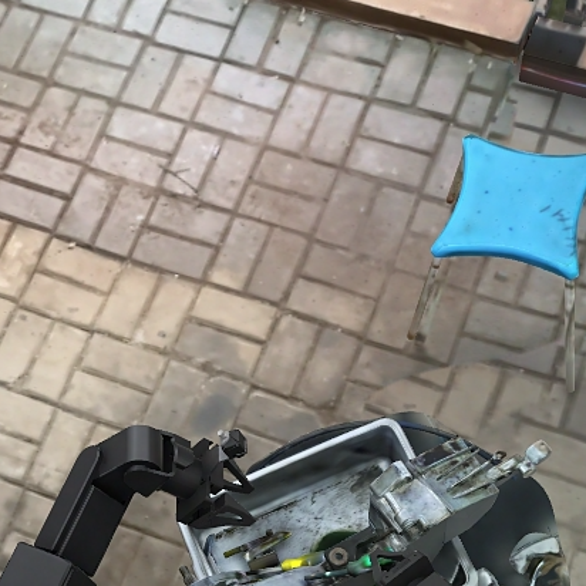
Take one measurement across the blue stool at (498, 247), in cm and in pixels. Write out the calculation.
Actual size: about 28.1 cm
Edges: (441, 232), (578, 270)
Size in pixels = sqrt((578 - 441)^2 + (270 - 232)^2) = 142 px
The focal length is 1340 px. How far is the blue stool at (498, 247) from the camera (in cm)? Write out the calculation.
Distance = focal length * actual size / size in pixels = 1340 * 28.1 / 142 = 265.2 cm
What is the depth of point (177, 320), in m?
3.225
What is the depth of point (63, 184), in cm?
342.2
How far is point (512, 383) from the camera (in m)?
3.032
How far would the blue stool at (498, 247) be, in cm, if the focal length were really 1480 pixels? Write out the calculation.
Distance = focal length * actual size / size in pixels = 1480 * 28.1 / 142 = 292.9 cm
